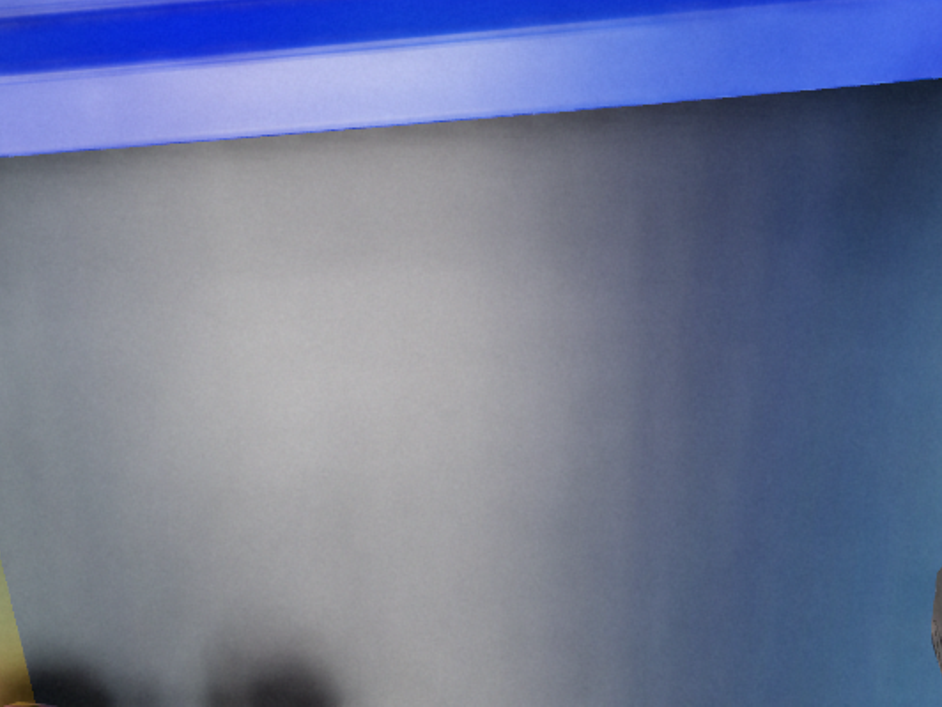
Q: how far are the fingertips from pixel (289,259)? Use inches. Approx. 1.6in
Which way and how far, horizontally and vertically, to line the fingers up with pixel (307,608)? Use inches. Left 0.3in / down 1.3in
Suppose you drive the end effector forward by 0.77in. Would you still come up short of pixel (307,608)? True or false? True
